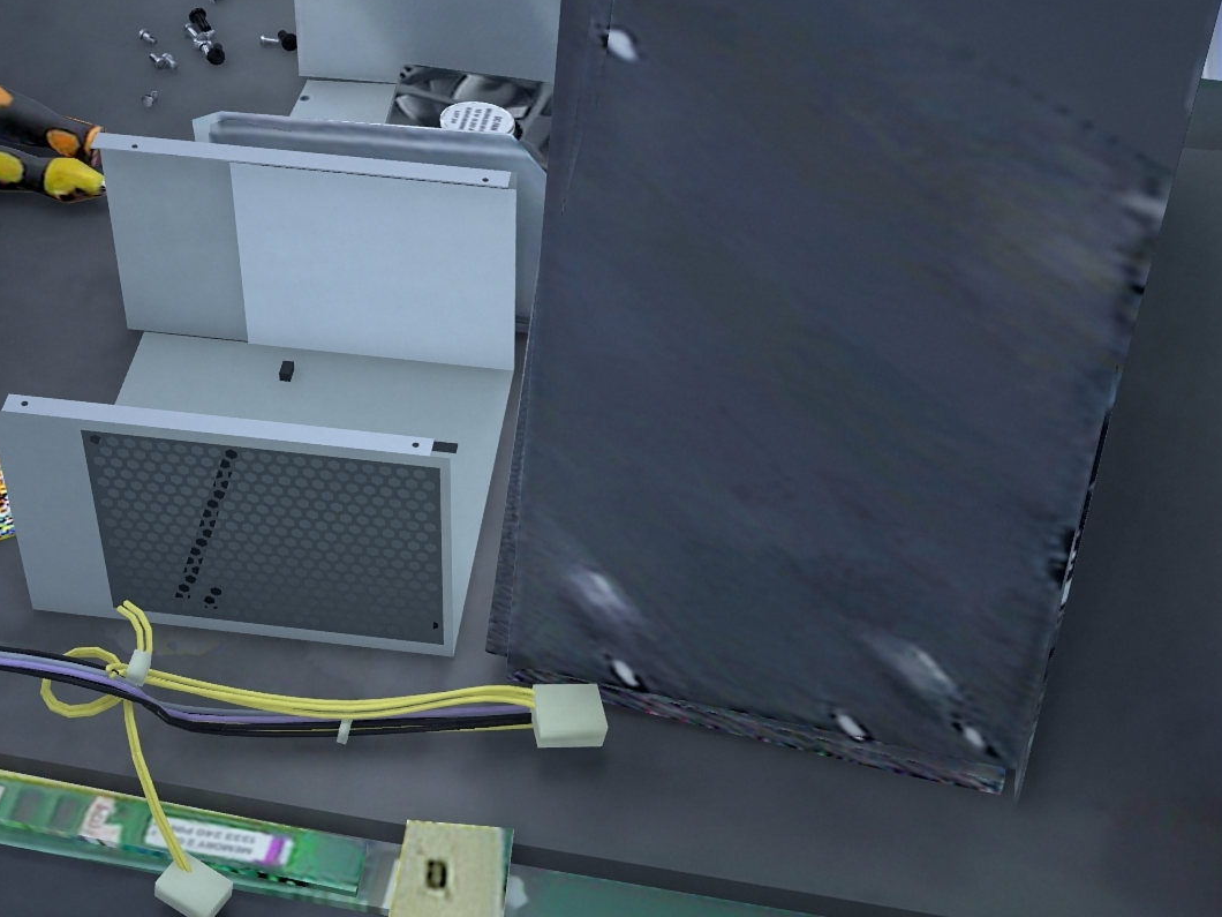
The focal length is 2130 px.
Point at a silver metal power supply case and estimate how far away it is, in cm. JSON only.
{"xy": [213, 443], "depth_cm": 63.5}
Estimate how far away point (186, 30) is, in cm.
94.1
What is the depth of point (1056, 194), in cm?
50.6
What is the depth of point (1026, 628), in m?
0.61
